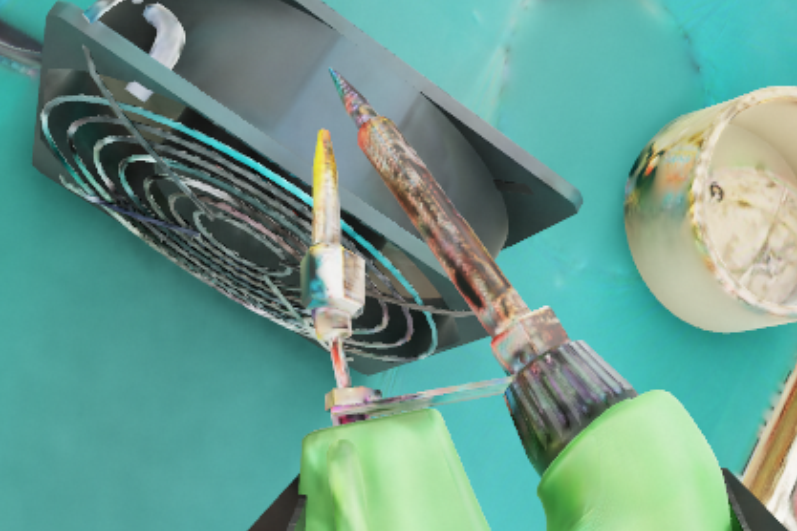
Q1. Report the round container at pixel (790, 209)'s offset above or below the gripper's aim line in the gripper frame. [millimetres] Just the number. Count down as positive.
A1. 56

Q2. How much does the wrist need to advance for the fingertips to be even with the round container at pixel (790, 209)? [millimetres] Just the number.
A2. 255

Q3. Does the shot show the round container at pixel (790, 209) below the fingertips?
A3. no

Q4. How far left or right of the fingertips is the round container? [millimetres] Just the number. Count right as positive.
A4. 112

